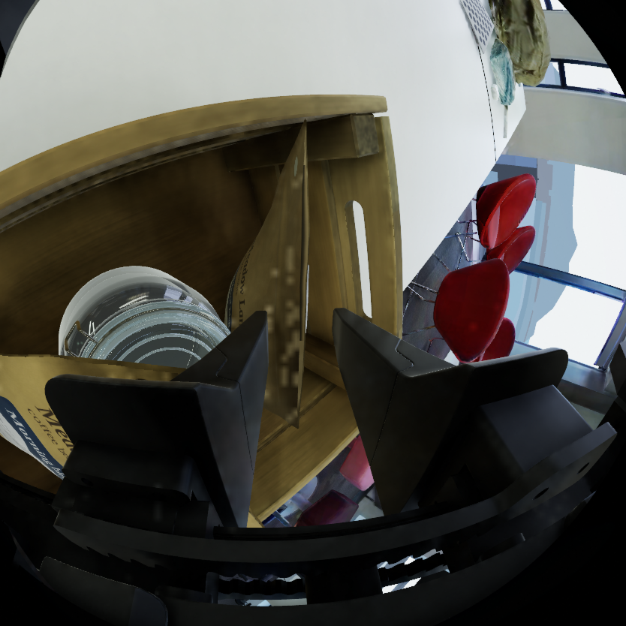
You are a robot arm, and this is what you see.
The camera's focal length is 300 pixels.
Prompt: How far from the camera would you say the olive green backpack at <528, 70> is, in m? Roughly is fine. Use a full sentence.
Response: In camera coordinates, the olive green backpack at <528, 70> has a depth of 0.77 metres.

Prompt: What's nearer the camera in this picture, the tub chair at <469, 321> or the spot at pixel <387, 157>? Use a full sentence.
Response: Looking at the tub chair at <469, 321> and the spot at pixel <387, 157>, what sits nearer the lens is the spot at pixel <387, 157>.

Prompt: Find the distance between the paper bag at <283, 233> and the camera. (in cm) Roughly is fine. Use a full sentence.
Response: The z-distance from the camera to the paper bag at <283, 233> is 13 centimetres.

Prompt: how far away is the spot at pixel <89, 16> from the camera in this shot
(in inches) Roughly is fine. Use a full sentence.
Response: The estimated depth of the spot at pixel <89, 16> from the camera is 4 inches.

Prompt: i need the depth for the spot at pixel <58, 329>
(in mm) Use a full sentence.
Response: The spot at pixel <58, 329> has a depth from the camera of 156 millimetres.

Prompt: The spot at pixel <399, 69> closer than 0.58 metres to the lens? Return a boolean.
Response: True

